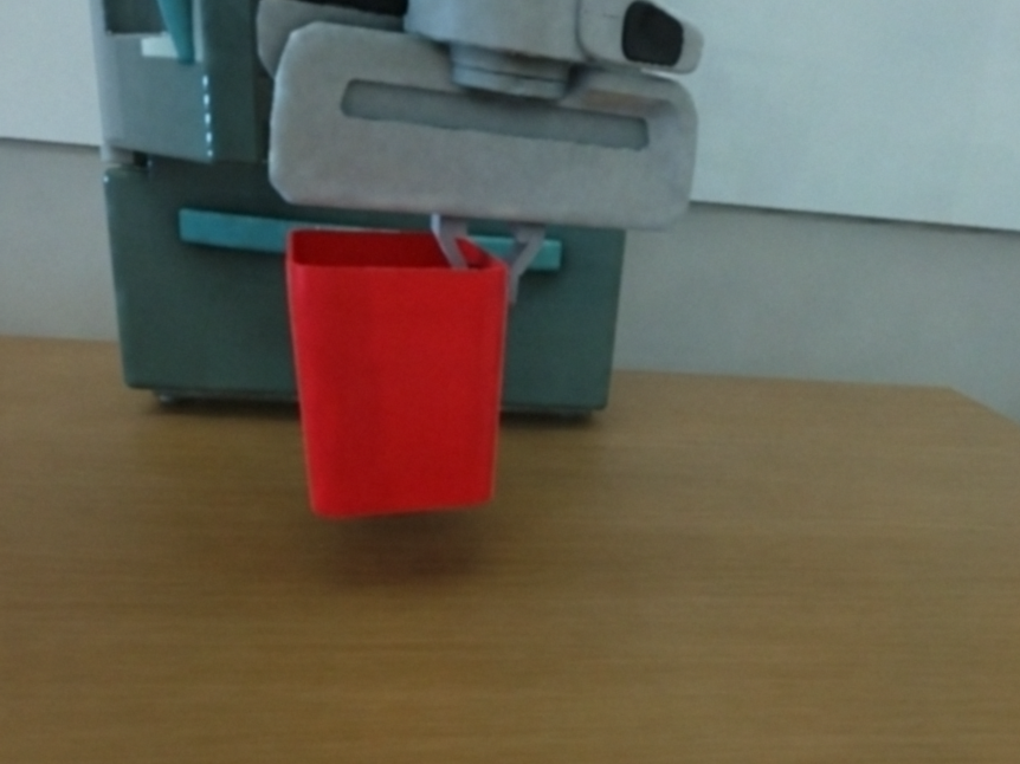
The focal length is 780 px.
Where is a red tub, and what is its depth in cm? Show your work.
Location: (440, 344)
Edge pixels: (297, 373), (501, 373)
Span in pixels = 501 - 297 = 204 px
Real span ≈ 9.0 cm
Distance = focal length × real span / span in pixels = 780 × 9.0 / 204 = 34.4 cm
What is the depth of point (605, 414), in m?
0.719
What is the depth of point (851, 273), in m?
0.950
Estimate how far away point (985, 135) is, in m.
0.913
